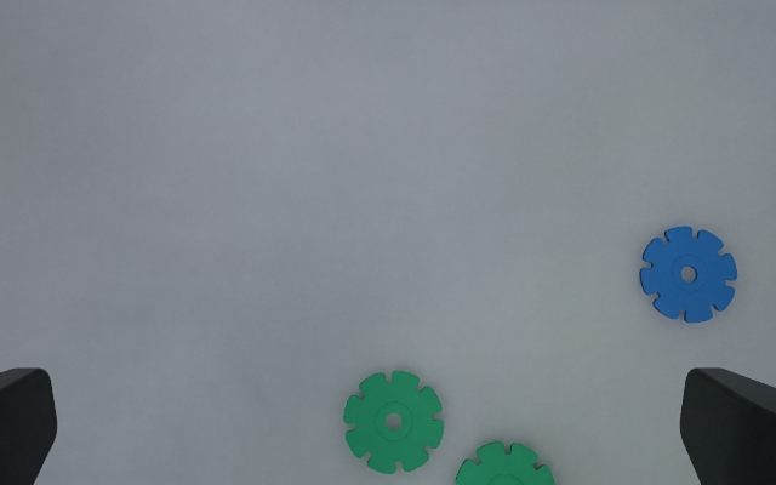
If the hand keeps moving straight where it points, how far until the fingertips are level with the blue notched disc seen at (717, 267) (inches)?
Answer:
5.4 in from the fingertips.
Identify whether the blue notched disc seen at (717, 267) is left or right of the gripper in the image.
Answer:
From what I can see, right.
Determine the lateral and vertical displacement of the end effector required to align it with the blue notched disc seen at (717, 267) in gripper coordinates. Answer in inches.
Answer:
Shift 4.6 in to the right and 1.0 in down.
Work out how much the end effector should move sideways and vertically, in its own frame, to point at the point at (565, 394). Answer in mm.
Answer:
In the gripper's own frame, pointing the fingers straight at the point at (565, 394) calls for a shift of 62 mm to the right and 65 mm down.
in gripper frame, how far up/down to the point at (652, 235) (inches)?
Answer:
The gripper's vertical error to the point at (652, 235), expressed in its own frame, is 0.6 in down.
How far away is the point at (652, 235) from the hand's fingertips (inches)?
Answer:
Close to 6.8 in.
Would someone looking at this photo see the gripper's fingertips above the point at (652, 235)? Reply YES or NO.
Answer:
NO.
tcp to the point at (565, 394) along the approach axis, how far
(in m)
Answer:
0.119 m or so.
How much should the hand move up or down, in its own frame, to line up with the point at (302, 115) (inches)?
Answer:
The gripper's vertical error to the point at (302, 115), expressed in its own frame, is 0.9 in up.
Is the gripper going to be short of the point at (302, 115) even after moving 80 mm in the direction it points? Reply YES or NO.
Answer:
YES
